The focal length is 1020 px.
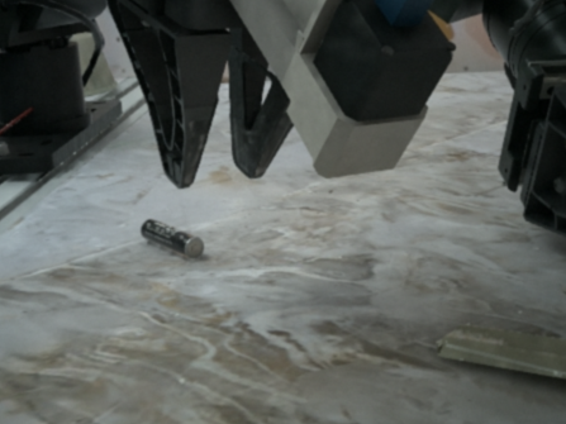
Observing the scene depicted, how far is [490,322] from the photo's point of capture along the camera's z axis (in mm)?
382

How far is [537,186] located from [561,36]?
0.08m

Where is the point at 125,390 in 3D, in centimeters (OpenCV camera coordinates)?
(-5.2, 6.0, 34.5)

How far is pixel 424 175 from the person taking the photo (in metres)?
0.59

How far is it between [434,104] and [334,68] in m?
0.52

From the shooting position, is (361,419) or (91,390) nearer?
(361,419)

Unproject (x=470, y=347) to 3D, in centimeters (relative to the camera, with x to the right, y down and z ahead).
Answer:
(6.3, 4.6, 34.8)

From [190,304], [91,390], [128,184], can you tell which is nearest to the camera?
[91,390]

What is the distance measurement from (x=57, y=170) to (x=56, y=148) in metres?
0.03

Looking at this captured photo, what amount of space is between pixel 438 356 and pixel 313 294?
78 mm

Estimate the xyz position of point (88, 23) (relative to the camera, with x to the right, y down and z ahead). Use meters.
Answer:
(-0.134, -0.129, 0.699)

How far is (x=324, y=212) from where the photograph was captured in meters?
0.53

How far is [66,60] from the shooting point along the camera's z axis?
711mm

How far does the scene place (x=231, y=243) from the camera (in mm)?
492

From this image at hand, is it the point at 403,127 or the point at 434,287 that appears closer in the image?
the point at 403,127

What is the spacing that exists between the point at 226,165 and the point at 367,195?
123 millimetres

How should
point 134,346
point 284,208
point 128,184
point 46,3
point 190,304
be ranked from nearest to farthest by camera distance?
point 134,346 < point 190,304 < point 284,208 < point 128,184 < point 46,3

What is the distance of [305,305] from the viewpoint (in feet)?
1.34

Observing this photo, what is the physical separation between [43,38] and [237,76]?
335 millimetres

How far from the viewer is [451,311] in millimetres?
393

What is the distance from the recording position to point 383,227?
0.50 metres

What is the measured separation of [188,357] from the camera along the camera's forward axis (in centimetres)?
36.7
